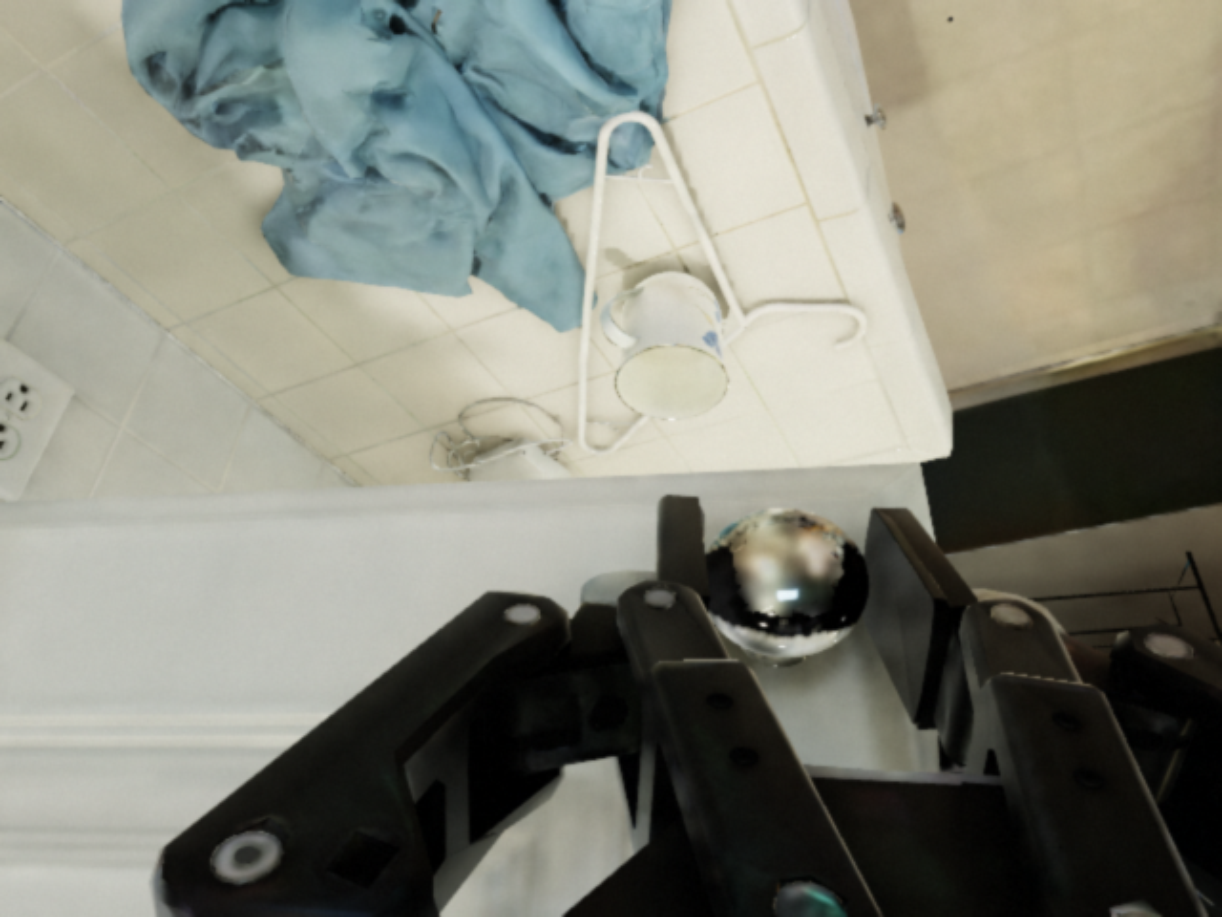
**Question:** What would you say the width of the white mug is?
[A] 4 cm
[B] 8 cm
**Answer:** [B] 8 cm

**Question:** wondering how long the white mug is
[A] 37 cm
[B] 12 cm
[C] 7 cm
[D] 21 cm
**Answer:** [B] 12 cm

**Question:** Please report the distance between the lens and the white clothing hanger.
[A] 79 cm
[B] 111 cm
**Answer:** [A] 79 cm

